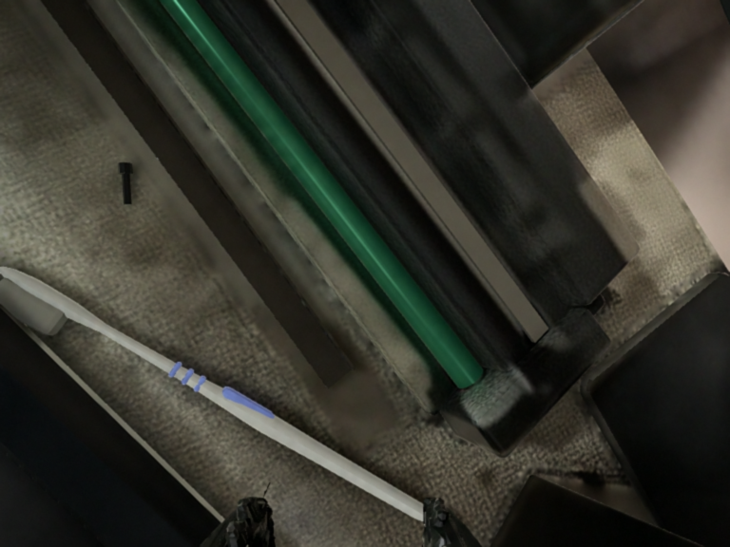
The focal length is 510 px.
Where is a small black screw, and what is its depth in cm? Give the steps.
Position in the image: (126, 189)
Opposite edges: (125, 162), (125, 204)
Span in pixels = 204 - 162 = 42 px
Actual span ≈ 1.5 cm
Distance = focal length × actual span / span in pixels = 510 × 1.5 / 42 = 18.2 cm
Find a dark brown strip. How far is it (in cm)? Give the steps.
Position in the image: (289, 318)
Opposite edges: (184, 194), (212, 173)
Span in pixels = √((212 - 184)² + (194 - 173)²) = 35 px
Actual span ≈ 1.4 cm
Distance = focal length × actual span / span in pixels = 510 × 1.4 / 35 = 20.4 cm
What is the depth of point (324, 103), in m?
0.183
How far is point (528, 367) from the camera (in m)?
0.188
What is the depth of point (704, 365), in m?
0.256
